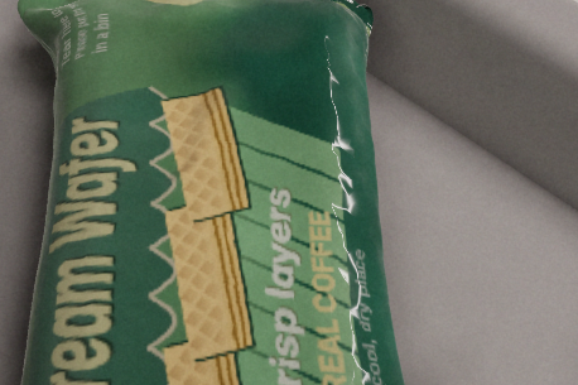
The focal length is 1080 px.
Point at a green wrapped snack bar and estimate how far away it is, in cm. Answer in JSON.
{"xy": [163, 242], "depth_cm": 11.3}
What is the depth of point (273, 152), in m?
0.12
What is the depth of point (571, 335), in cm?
13.5
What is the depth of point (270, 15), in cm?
13.5
